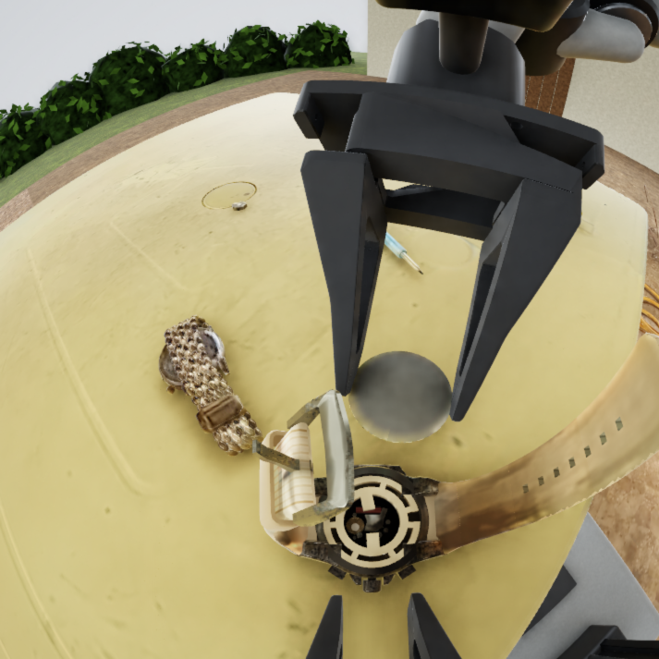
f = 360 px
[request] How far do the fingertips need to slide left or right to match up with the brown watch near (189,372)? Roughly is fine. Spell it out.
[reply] left three inches
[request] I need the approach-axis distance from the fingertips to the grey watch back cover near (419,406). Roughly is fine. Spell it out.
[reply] two inches
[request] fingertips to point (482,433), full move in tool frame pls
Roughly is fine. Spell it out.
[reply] right two inches, then up one inch, then forward three inches
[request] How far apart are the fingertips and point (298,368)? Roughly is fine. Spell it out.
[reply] four inches
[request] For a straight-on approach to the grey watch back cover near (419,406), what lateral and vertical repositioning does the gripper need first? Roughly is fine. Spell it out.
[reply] right one inch, then up two inches
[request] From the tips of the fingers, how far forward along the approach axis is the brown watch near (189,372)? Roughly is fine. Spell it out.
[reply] three inches
